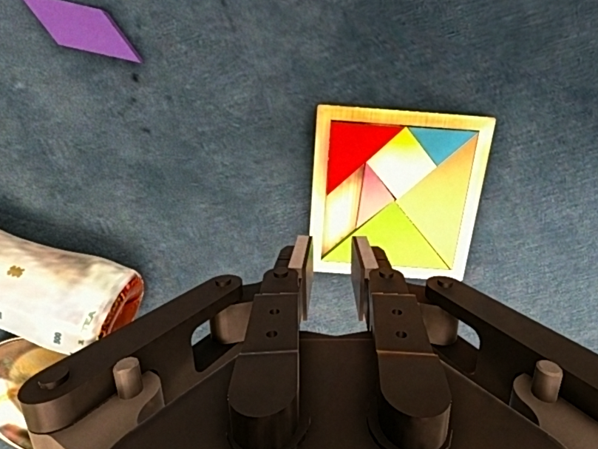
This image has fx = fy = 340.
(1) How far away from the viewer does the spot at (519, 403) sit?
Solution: 7.3 cm
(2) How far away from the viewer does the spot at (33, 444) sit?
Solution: 7.5 cm
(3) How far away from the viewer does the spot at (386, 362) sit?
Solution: 6.5 cm
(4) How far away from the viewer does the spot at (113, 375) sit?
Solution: 8.0 cm
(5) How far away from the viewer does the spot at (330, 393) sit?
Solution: 7.0 cm
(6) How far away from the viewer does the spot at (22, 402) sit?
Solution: 7.1 cm
